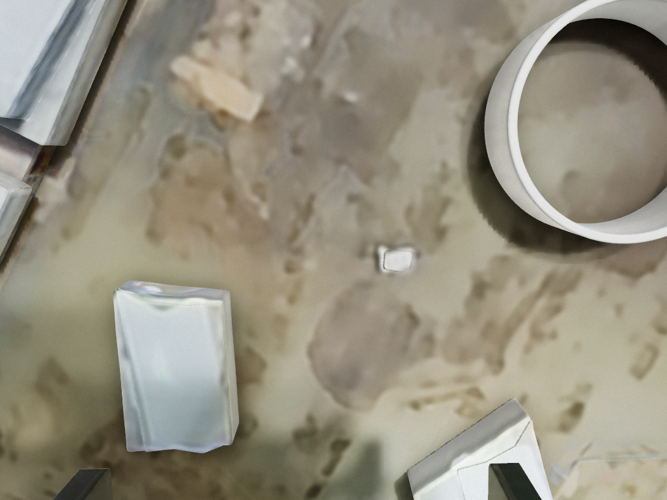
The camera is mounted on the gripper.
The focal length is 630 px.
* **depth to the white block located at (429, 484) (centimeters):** 23.8
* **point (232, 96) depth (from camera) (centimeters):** 23.3
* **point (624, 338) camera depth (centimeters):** 24.9
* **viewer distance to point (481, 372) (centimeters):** 25.1
